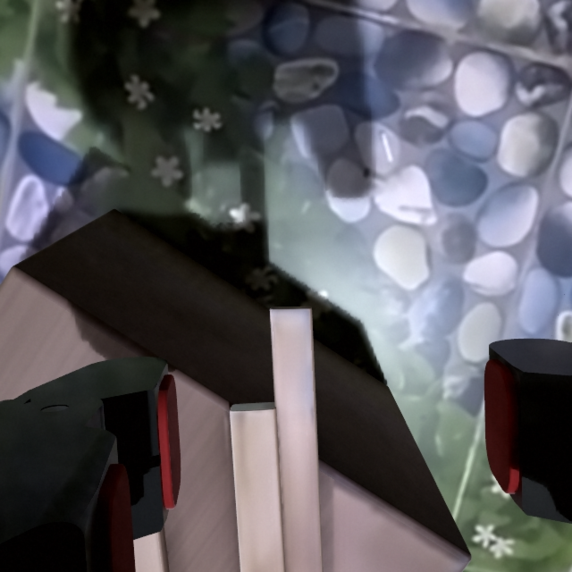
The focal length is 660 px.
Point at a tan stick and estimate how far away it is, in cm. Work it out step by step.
Position in the image: (262, 444)
Endpoints: (235, 489), (280, 486)
Size in pixels = sqrt((280 - 235)**2 + (489 - 486)**2) = 45 px
Actual size ~ 1.9 cm
Distance = focal length * actual size / size in pixels = 660 * 1.9 / 45 = 27.9 cm
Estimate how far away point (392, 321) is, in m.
0.526
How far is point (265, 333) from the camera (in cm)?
43.7
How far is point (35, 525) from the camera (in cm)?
9.0
